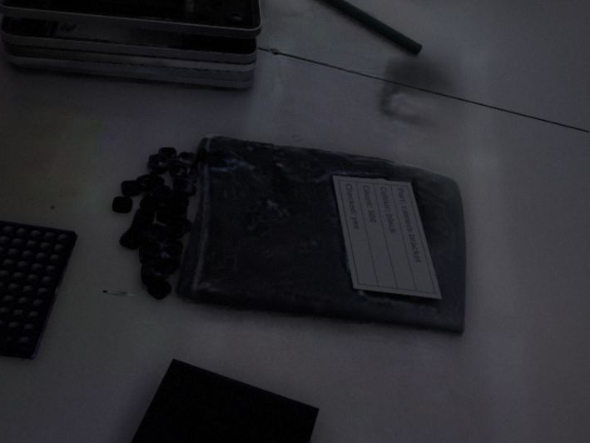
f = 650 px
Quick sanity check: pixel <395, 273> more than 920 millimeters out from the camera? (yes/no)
No
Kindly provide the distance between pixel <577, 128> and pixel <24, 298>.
Around 432 millimeters
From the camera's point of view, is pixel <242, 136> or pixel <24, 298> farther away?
Pixel <242, 136>
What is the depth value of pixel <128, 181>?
Around 400 millimeters
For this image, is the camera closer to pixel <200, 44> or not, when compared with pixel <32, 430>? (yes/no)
No
